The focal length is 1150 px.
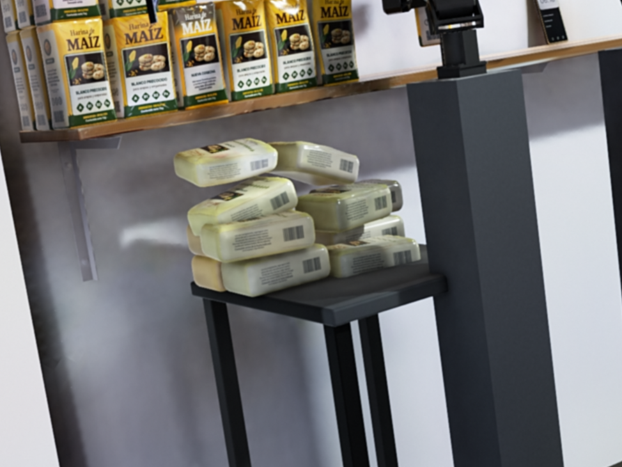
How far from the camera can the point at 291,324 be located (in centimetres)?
256.4

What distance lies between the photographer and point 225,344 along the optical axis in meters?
2.274

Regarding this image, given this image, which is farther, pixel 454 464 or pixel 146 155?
pixel 146 155

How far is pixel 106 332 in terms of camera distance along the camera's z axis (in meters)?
2.331

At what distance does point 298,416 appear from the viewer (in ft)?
8.490

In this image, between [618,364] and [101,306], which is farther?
[618,364]

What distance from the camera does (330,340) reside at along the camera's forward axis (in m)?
1.921

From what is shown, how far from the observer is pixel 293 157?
2154mm

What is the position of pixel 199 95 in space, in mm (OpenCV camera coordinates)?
(-205, -252, 2099)

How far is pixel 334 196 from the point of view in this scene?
214.6 centimetres

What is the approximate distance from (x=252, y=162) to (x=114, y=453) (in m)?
0.692

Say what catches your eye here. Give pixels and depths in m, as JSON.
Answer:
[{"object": "phone", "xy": [546, 4], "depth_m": 2.884}, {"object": "pale yellow pack", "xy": [229, 205], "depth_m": 2.069}]

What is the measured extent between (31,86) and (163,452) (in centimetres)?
82.2

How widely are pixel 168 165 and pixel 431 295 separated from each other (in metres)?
0.689

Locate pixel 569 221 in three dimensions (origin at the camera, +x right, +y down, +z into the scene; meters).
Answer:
(0.675, -0.031, 2.999)

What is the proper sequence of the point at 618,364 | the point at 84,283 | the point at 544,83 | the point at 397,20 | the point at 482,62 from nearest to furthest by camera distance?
the point at 482,62 → the point at 84,283 → the point at 397,20 → the point at 544,83 → the point at 618,364

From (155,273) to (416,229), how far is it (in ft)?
2.236

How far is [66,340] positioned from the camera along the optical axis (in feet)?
7.503
